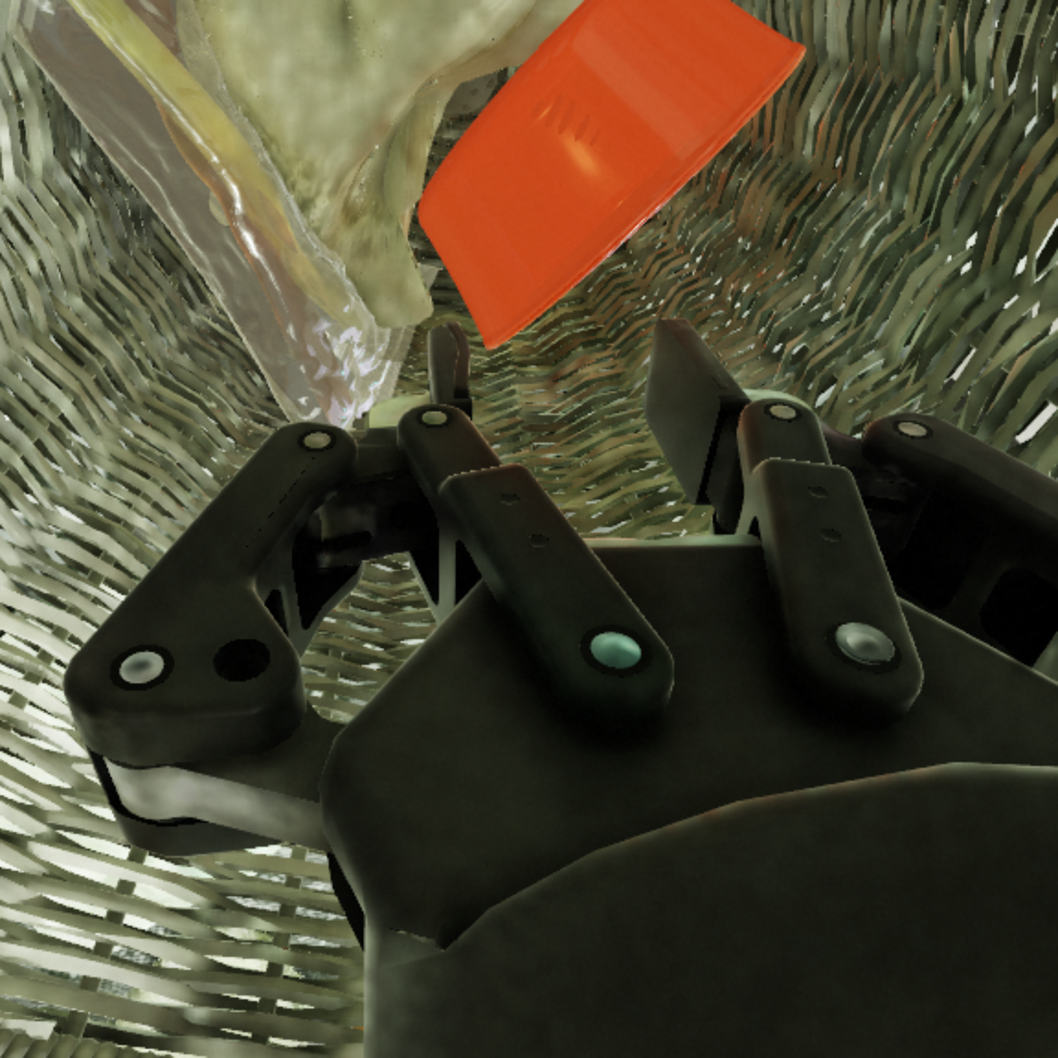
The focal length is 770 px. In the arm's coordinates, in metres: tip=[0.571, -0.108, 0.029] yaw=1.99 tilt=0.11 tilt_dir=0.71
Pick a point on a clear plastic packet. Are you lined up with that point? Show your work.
Clear plastic packet: pixel (239, 208)
Where the gripper would land: (514, 258)
Offset right in the image ≈ -0.071 m
Offset up in the image ≈ 0.010 m
Image right, in the arm's axes = (cos(yaw), sin(yaw)) = (cos(1.99), sin(1.99)) = (-0.407, 0.913)
Image up, in the arm's axes = (-sin(yaw), cos(yaw)) = (-0.913, -0.407)
Move = offset right × image right + offset up × image up = -0.071 × (-0.407, 0.913) + 0.010 × (-0.913, -0.407) = (0.020, -0.069) m
Target = tip + move = (0.571, -0.108) + (0.020, -0.069) = (0.591, -0.177) m
Distance to move = √(0.020² + (-0.069)²) = 0.072 m
Lined up (within 0.02 m)? 0.072 ≥ 0.02, so no
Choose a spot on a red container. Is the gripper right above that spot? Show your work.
Red container: pixel (566, 162)
Where the gripper would land: (514, 258)
Offset right in the image ≈ 0.011 m
Offset up in the image ≈ 0.024 m
Image right, in the arm's axes = (cos(yaw), sin(yaw)) = (cos(1.99), sin(1.99)) = (-0.407, 0.913)
Image up, in the arm's axes = (-sin(yaw), cos(yaw)) = (-0.913, -0.407)
Move = offset right × image right + offset up × image up = 0.011 × (-0.407, 0.913) + 0.024 × (-0.913, -0.407) = (-0.026, 0.000) m
Target = tip + move = (0.571, -0.108) + (-0.026, 0.000) = (0.545, -0.108) m
Distance to move = √((-0.026)² + 0.000²) = 0.026 m
Lined up (within 0.02 m)? 0.026 ≥ 0.02, so no
